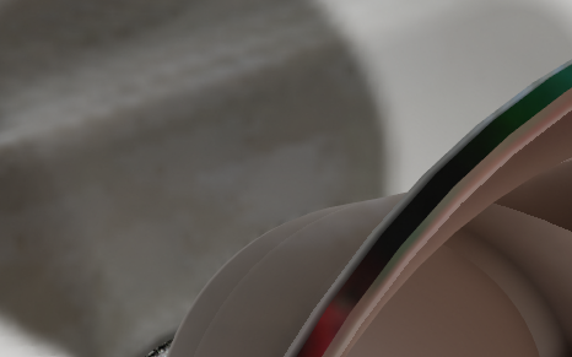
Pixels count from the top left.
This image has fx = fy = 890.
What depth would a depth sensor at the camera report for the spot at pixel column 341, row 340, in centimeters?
6.9 cm
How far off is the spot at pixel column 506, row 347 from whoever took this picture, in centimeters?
24.3 cm
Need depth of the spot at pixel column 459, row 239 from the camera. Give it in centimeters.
24.0 cm
